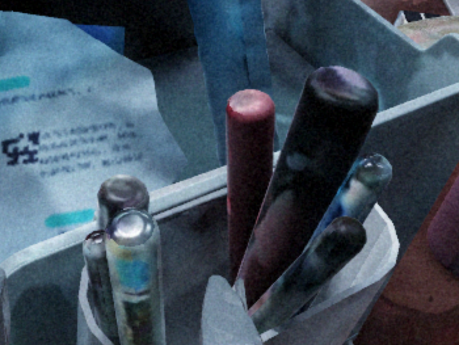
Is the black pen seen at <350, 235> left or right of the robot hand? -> right
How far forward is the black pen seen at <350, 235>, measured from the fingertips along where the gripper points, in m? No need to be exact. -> approx. 0.03 m
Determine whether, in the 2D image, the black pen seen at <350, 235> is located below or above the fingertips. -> above
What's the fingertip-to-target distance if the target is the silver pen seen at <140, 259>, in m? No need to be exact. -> approx. 0.02 m
